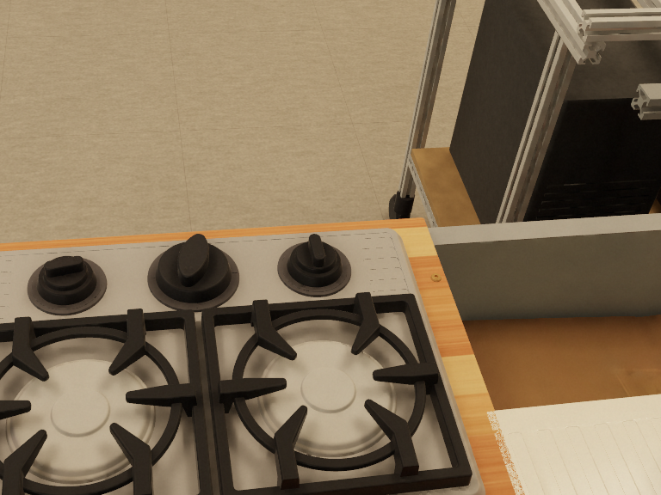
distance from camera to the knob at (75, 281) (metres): 0.55
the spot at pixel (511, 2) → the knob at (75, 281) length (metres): 0.70
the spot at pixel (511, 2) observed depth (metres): 1.07
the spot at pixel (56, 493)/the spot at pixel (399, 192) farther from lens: spot at pixel (399, 192)
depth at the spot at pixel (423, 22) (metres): 1.86
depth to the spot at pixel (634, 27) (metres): 0.79
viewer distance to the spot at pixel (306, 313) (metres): 0.55
